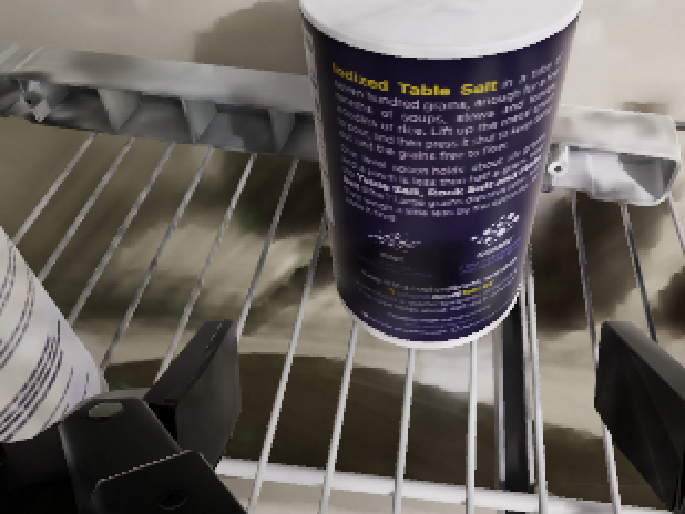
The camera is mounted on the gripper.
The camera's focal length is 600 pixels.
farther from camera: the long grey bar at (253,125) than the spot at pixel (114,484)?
yes
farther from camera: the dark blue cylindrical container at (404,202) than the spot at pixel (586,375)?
no
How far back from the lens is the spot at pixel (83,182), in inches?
around 20.5 in
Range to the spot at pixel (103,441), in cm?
around 7.9 cm
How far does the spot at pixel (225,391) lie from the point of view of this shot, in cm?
around 11.9 cm
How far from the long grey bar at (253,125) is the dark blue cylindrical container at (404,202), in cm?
around 19.5 cm
